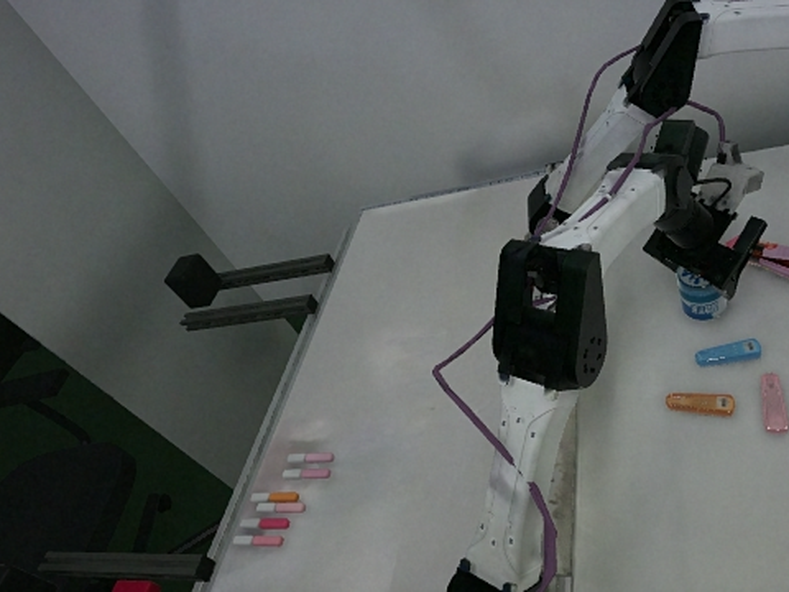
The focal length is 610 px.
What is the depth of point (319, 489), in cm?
94.2
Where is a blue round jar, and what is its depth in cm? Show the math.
Position in the image: (696, 303)
Endpoints: (680, 303), (725, 307)
Apparent size = √((725 - 680)² + (307 - 303)²) = 45 px
Actual size ≈ 6.4 cm
Depth = focal length · actual size / apparent size = 610 · 6.4 / 45 = 86.8 cm
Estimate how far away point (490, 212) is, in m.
1.274
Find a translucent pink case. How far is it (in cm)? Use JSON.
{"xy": [775, 402], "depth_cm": 78.0}
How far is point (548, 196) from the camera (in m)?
0.929
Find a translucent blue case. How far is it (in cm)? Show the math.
Position in the image: (717, 356)
Endpoints: (700, 359), (760, 347)
Apparent size = √((760 - 700)² + (359 - 347)²) = 61 px
Actual size ≈ 8.1 cm
Depth = focal length · actual size / apparent size = 610 · 8.1 / 61 = 81.0 cm
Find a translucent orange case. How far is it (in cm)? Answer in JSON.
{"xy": [705, 402], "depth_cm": 81.3}
